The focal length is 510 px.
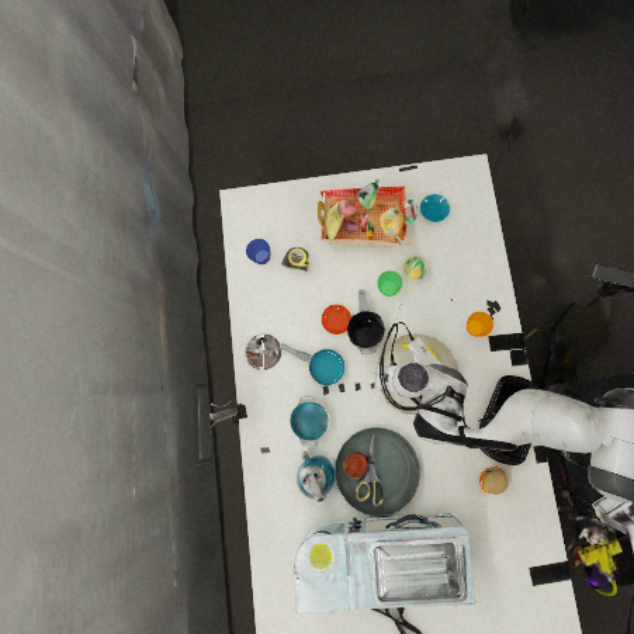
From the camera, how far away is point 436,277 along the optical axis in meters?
1.644

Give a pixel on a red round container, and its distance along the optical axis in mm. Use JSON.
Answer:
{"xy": [356, 458], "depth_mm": 1547}

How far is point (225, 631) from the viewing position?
2.129 meters

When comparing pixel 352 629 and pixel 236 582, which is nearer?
pixel 352 629

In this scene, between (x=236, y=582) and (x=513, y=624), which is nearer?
(x=513, y=624)

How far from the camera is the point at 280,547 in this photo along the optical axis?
5.085 feet

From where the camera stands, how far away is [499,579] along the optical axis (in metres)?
1.485

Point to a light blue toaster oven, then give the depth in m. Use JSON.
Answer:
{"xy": [340, 557], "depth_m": 1.335}

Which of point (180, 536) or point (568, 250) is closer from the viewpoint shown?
point (180, 536)

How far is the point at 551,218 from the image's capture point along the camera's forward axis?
241.7 centimetres

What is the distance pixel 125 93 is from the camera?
1.837m

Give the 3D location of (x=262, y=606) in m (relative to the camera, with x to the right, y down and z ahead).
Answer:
(-0.158, 0.839, 1.528)

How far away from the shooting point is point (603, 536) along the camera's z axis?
1.477m

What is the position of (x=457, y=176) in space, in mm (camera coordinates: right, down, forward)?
(470, -470, 1694)

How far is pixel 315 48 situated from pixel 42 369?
224.7 centimetres

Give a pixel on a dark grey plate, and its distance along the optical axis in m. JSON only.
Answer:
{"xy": [395, 467], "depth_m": 1.554}

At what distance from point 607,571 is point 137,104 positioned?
2185 mm

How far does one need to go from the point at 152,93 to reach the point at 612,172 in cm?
214.3

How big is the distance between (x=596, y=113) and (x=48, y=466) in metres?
2.731

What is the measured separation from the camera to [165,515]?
1667mm

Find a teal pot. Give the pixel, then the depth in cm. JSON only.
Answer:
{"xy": [307, 426], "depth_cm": 159.9}

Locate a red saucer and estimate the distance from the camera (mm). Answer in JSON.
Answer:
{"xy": [331, 322], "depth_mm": 1646}

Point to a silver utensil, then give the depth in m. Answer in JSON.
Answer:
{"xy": [264, 345], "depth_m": 1.642}
